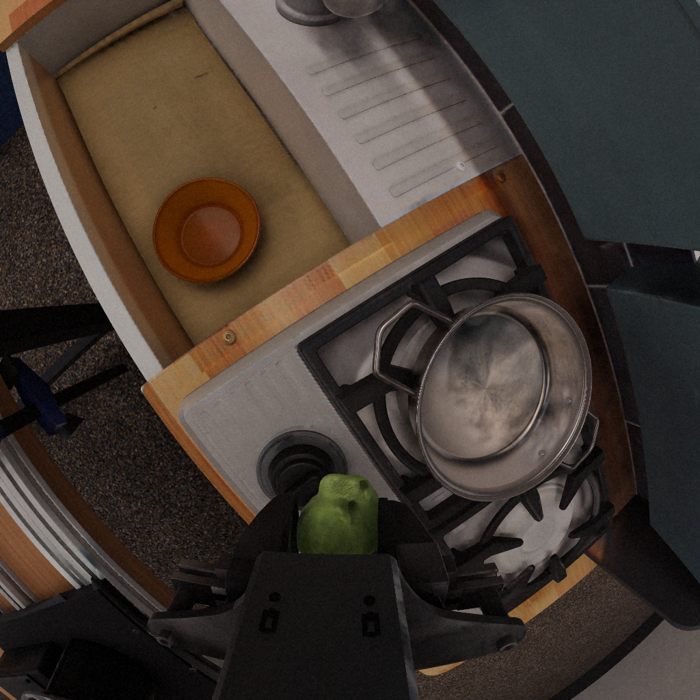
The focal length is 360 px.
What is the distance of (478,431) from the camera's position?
0.180 meters

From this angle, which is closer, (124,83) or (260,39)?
(260,39)

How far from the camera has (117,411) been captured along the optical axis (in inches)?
26.52

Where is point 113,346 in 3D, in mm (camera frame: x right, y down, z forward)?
(-499, -6, 654)

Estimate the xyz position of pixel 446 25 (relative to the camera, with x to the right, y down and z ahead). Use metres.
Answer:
(0.062, -0.209, 0.162)

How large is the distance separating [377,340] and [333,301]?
2.14 inches

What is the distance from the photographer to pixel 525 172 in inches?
7.77

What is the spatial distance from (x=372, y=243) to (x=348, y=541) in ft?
0.477

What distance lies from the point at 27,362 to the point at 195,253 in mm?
741

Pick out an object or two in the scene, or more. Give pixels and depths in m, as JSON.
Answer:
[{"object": "orange round container", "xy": [214, 215], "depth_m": 0.255}, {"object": "silver metal pot", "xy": [474, 388], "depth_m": 0.176}]

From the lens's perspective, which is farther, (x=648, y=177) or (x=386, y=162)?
(x=386, y=162)

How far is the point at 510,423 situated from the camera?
0.183 m

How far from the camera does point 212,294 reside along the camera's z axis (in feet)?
0.866

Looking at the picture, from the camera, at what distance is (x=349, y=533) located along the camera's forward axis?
11.4 centimetres

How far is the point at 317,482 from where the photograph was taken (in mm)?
168

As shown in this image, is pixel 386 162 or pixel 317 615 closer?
pixel 317 615

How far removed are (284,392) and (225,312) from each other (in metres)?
0.118

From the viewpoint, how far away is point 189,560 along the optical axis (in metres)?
0.092
